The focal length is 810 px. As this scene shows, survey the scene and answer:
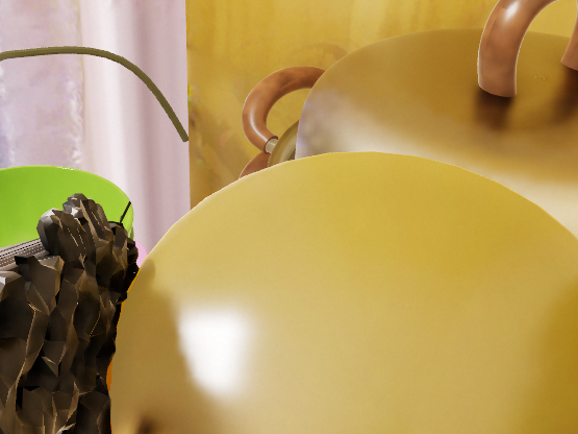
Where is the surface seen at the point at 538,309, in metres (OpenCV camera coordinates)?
(0.023, 0.008, 0.073)

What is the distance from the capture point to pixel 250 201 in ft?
0.262

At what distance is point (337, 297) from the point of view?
0.240 feet

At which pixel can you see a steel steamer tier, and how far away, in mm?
(256, 106), 538 mm

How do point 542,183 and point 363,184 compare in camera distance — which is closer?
point 363,184

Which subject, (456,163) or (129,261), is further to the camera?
(456,163)

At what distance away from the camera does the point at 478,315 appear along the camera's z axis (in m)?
0.072

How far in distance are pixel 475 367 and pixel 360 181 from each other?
23 millimetres

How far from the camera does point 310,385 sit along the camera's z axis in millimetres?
68

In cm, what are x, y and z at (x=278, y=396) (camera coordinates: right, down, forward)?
(-0.1, 1.5, 6.7)

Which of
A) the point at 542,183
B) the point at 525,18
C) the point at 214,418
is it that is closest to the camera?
the point at 214,418

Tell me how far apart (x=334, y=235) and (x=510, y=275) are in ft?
0.055

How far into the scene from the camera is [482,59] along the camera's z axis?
39.3 centimetres

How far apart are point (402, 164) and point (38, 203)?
24.65 inches

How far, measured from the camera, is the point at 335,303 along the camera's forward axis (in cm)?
7.3

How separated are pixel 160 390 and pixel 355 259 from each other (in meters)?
0.022

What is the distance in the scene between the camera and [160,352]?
6.9cm

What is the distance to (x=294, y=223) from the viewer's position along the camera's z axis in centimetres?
7.8
